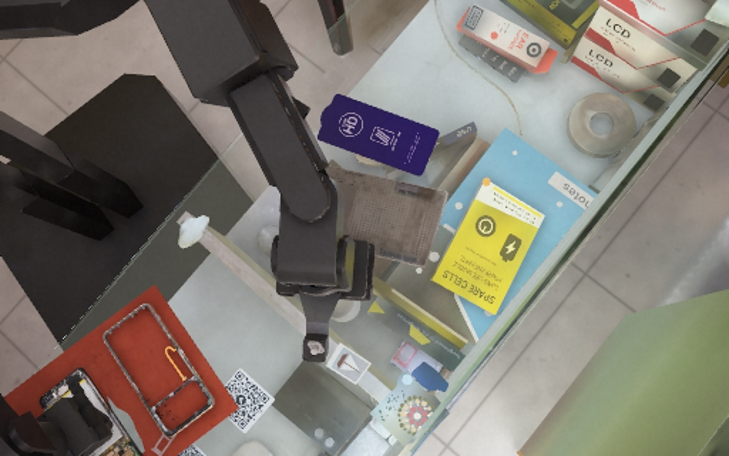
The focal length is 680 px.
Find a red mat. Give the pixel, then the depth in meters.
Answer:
(121, 389), 0.909 meters

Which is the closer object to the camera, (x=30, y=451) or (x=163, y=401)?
(x=30, y=451)

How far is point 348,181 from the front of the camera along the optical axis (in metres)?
0.930

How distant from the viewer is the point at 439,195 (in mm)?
915

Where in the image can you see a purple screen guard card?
(339,118)

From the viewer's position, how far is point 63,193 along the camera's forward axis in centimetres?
160.0

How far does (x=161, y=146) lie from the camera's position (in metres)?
1.809

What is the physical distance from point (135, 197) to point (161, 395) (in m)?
0.980

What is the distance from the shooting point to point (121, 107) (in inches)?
72.48

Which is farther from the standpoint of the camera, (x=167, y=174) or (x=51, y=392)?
(x=167, y=174)

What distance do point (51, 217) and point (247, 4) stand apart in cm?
106.2

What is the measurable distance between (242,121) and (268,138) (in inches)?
1.37

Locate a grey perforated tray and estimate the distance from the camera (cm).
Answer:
(383, 208), 91.8 cm

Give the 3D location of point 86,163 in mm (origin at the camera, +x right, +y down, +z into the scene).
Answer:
(-633, -147, 1557)

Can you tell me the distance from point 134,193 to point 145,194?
0.031m

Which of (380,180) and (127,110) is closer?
(380,180)

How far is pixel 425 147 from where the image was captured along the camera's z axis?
93.5cm

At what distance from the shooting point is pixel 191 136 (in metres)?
1.807

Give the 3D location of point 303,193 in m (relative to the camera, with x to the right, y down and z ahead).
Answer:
(-0.058, -0.034, 0.658)

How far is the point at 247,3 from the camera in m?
0.664
